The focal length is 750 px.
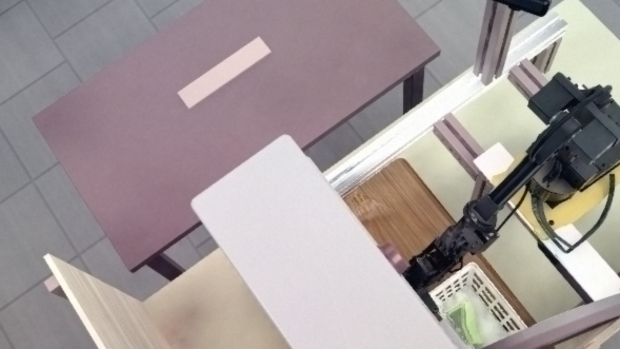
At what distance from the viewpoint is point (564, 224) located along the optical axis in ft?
3.909

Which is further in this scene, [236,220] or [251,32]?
[251,32]

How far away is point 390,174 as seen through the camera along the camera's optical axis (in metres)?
1.360

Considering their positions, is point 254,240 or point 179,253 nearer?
point 254,240

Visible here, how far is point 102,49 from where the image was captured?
2539mm

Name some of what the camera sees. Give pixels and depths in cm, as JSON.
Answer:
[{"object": "green towel", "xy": [471, 323], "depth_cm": 121.2}, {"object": "washing machine door", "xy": [576, 322], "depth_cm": 91.4}]

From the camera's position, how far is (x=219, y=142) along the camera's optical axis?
1.564 m

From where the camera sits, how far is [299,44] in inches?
63.73

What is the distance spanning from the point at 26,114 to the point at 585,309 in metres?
2.056

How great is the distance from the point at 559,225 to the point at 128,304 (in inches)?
29.89

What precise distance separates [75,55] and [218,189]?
1.851 metres

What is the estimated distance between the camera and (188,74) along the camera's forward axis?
1626mm

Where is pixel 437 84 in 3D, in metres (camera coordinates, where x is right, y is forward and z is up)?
(0.401, 2.356, 0.281)

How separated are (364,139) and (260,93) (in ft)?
2.572

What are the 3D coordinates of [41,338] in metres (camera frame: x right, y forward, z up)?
(-0.802, 2.229, -0.491)

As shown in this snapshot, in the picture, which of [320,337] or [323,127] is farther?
[323,127]

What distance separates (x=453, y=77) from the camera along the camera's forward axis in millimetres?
2358

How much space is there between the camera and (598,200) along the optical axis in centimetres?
119.8
